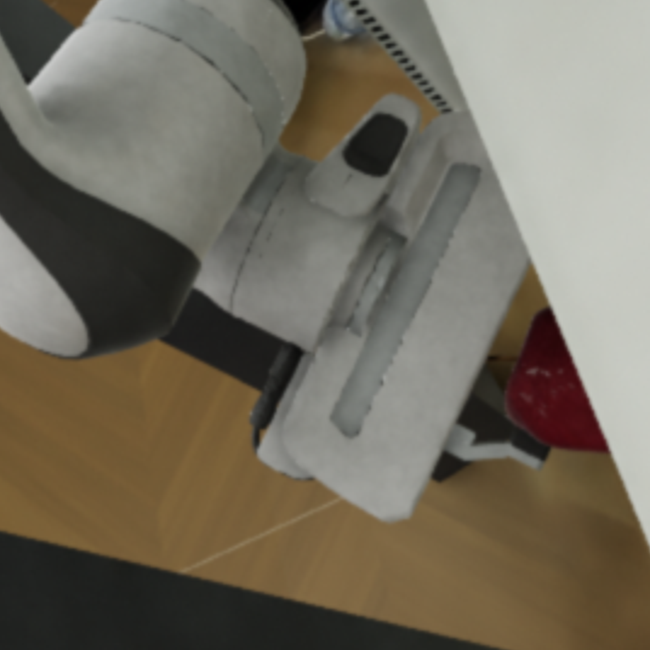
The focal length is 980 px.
Q1. I need the actual distance from pixel x=447, y=263 to pixel x=149, y=643, not the on-screen one. A rough figure will do.
A1. approx. 0.22 metres

Q2. How far back from the lens is pixel x=265, y=192? A rough figure will do.
A2. approx. 0.45 metres

Q3. Pixel x=149, y=643 or pixel x=413, y=525, farther from camera?
A3. pixel x=413, y=525

Q4. Camera-to-pixel x=447, y=263 range? A rough figure will do.
A4. approx. 0.47 metres

